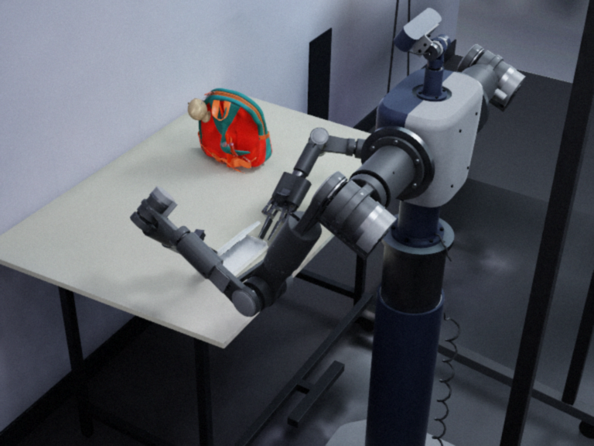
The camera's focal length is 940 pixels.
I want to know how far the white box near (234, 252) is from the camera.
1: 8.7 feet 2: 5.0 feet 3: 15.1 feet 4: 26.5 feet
1
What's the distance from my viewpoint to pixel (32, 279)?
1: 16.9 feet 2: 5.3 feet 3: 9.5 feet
3
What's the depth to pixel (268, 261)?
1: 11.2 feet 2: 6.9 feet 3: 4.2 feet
2
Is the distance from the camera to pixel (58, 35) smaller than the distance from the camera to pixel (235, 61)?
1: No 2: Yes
2
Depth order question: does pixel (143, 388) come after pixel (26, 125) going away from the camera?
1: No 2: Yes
2
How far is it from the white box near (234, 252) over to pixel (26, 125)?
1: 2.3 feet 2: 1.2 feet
1
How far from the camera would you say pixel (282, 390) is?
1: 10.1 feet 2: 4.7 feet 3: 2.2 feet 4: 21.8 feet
1
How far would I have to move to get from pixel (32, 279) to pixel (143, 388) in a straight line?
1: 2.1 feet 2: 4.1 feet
1
